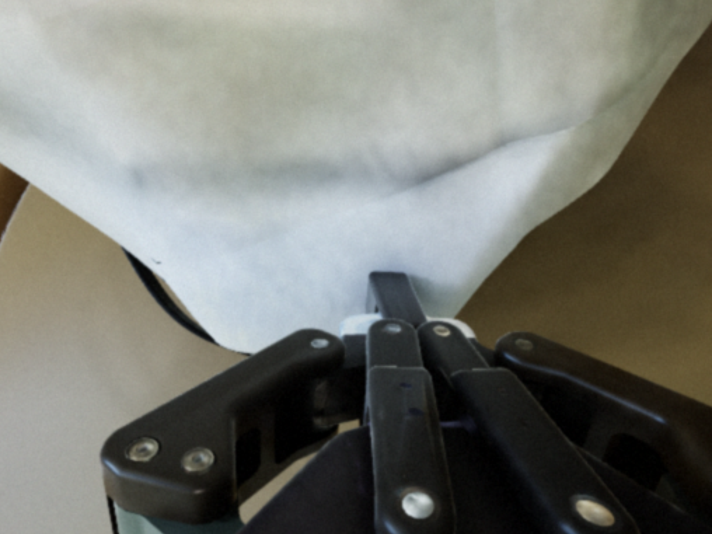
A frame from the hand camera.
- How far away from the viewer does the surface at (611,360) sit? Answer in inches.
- approximately 9.0 inches
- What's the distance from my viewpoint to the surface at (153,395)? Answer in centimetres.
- approximately 24.4 centimetres
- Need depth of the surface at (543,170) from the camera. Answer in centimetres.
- approximately 16.2 centimetres
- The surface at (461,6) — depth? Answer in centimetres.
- approximately 14.7 centimetres
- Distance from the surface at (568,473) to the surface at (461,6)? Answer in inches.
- approximately 4.7 inches
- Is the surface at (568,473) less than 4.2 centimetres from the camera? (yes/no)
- no
